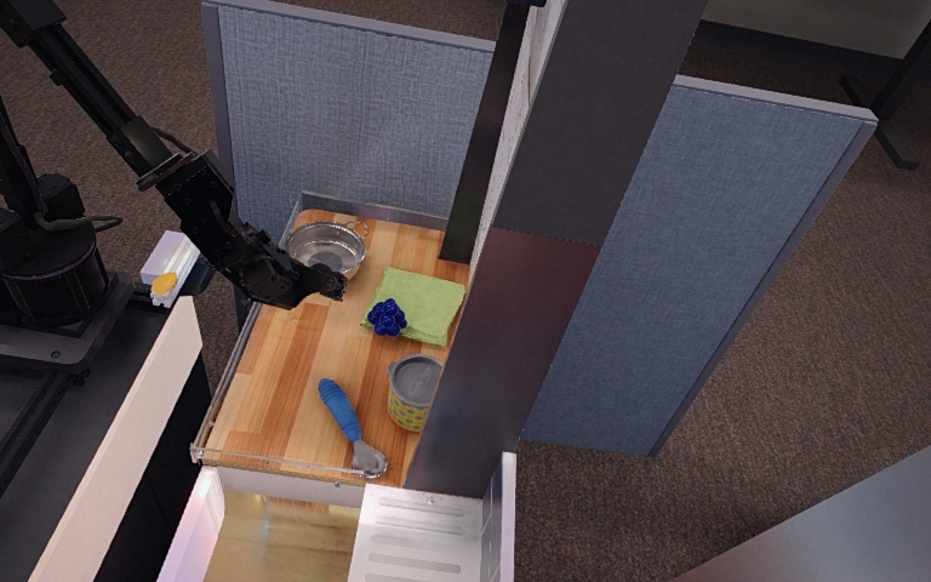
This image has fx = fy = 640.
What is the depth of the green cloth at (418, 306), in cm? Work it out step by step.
True size ≈ 10.3 cm
Edge pixels: (373, 295), (454, 316)
Size in the image = √((454 − 373)² + (316 − 295)²) = 84 px
Depth = focal length × true size / size in the image = 640 × 10.3 / 84 = 78.5 cm
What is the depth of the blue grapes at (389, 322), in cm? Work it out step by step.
True size ≈ 4.4 cm
Edge pixels: (378, 302), (396, 335)
Size in the image = √((396 − 378)² + (335 − 302)²) = 38 px
Depth = focal length × true size / size in the image = 640 × 4.4 / 38 = 74.1 cm
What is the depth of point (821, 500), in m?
1.32
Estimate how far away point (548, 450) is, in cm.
129.6
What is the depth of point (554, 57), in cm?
30.2
